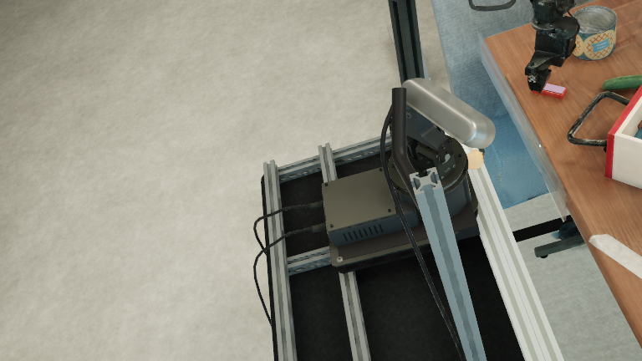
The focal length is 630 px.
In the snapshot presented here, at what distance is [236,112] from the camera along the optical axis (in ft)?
7.296

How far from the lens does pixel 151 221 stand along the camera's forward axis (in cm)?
201.0

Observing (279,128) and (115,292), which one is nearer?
(115,292)

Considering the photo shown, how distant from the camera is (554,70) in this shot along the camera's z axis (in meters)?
0.979

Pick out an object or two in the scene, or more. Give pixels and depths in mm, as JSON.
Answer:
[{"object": "drawer", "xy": [620, 136], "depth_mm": 762}, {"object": "green cucumber", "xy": [612, 84], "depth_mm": 907}]

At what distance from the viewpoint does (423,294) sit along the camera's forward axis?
0.844m

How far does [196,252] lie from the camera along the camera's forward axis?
186.9cm

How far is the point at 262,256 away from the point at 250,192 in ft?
0.826

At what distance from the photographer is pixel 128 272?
1900mm

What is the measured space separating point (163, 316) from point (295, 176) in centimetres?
90.3

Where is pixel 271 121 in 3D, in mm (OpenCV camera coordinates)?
(-168, -199, 2137)

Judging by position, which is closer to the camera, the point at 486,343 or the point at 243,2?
the point at 486,343

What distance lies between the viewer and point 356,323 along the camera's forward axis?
2.654 feet

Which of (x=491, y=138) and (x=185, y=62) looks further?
(x=185, y=62)

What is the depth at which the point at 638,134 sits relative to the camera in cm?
80.3

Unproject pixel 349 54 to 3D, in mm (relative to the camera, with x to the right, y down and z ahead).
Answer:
(99, -445, 2236)

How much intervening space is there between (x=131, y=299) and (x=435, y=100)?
5.034ft

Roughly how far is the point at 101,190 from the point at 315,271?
57.71 inches
